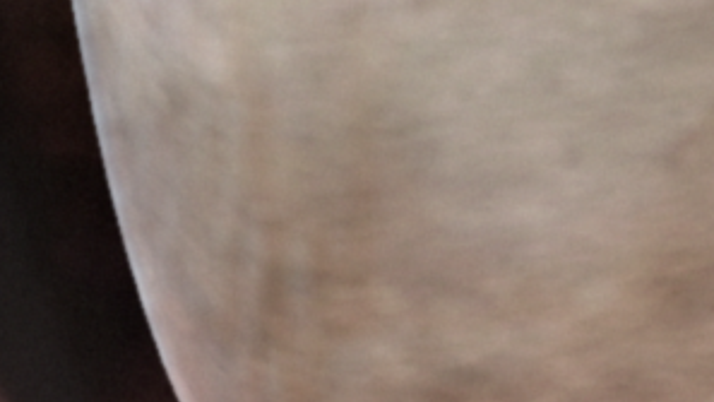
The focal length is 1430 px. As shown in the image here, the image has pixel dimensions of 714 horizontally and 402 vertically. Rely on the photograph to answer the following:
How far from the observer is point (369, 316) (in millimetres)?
160

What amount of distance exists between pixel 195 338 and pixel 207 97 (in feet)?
0.15

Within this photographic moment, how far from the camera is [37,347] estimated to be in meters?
0.21

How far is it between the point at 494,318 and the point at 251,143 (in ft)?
0.12

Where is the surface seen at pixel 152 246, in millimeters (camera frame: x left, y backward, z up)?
(25, -175, -6)

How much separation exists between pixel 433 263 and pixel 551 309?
0.02m

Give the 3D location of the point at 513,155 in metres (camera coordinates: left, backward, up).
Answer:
(-0.016, -0.145, 0.005)

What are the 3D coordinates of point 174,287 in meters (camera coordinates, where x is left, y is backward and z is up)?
(0.022, -0.175, -0.010)

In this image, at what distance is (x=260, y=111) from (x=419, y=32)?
0.059 ft

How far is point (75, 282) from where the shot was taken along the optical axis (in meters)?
0.20

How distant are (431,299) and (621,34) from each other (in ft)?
0.13

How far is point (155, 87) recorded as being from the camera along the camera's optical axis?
0.15 meters

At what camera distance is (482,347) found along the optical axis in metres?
0.17

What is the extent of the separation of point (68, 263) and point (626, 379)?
7.8 centimetres

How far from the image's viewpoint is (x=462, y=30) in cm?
13.5

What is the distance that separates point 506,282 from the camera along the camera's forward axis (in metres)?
0.16

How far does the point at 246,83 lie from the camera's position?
13.9 cm

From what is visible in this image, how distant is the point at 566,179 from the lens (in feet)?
0.48
